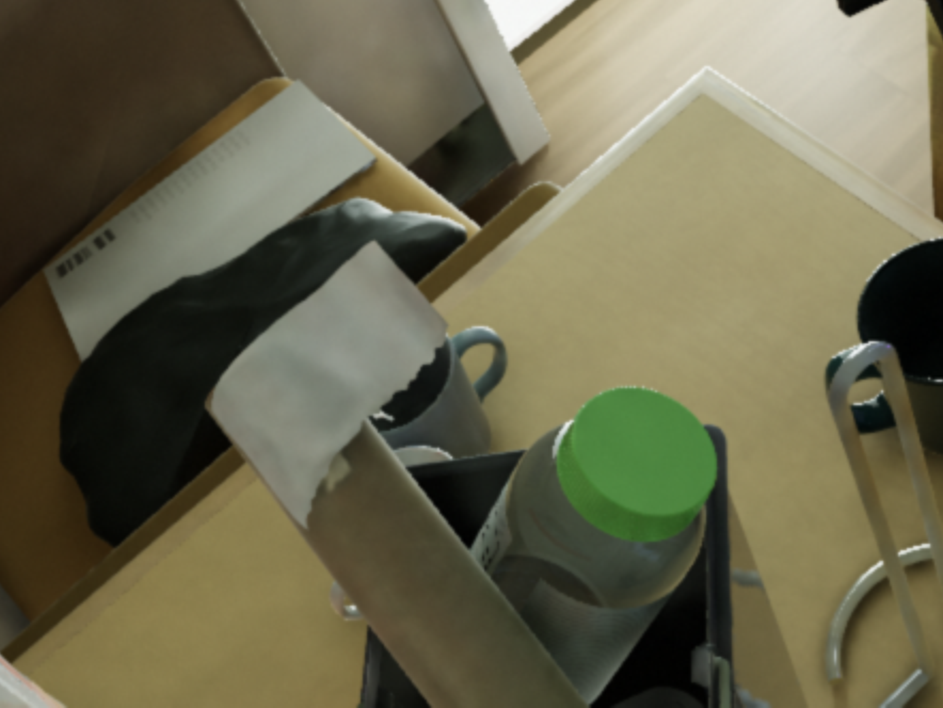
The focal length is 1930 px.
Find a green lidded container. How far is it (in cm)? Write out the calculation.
Pixel: (647, 440)
Edge pixels: (572, 421), (701, 507)
Span in the image = sqrt((701 - 572)^2 + (507 - 421)^2) = 155 px
Actual span: about 5.8 cm
Distance = focal length * actual span / span in the image = 1930 * 5.8 / 155 = 72.2 cm
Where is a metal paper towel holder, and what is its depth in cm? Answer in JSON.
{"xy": [862, 470], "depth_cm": 89.8}
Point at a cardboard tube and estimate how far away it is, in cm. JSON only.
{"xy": [389, 331], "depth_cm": 76.5}
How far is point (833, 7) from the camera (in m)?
2.500
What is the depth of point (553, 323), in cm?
129.7
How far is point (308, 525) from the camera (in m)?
0.744
